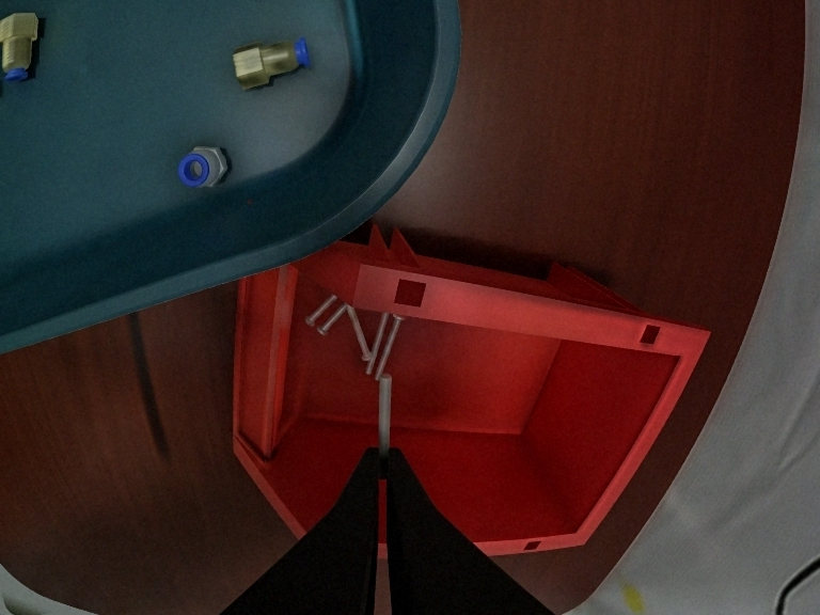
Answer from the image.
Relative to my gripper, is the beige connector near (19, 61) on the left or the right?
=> Left.
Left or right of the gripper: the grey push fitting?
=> Left.
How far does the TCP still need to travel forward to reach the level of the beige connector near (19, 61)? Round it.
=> Roughly 5 cm.
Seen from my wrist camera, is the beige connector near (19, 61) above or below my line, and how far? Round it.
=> 13 cm up.
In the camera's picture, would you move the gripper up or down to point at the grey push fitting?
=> Up.
